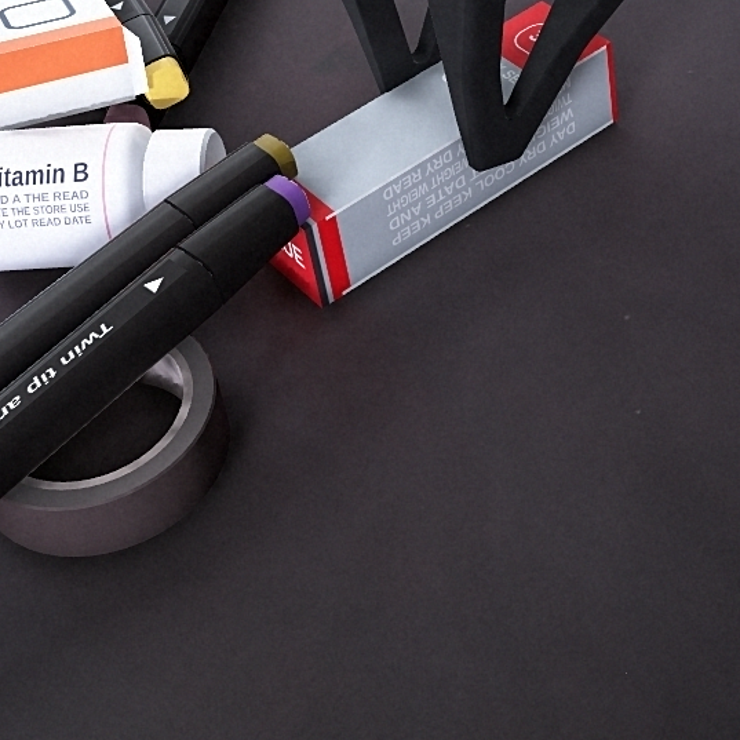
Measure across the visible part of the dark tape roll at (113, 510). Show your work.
Actual size: about 4.9 cm
Edges: (41, 552), (221, 395)
Apparent size = sqrt((221 - 41)^2 + (552 - 395)^2) = 239 px
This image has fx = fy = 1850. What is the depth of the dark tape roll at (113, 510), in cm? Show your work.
Depth = focal length * actual size / apparent size = 1850 * 4.9 / 239 = 37.9 cm
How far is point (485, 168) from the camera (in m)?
0.443
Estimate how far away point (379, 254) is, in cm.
43.8
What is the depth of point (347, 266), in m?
0.433
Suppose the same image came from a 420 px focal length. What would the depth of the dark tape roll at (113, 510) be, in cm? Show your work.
Depth = focal length * actual size / apparent size = 420 * 4.9 / 239 = 8.6 cm
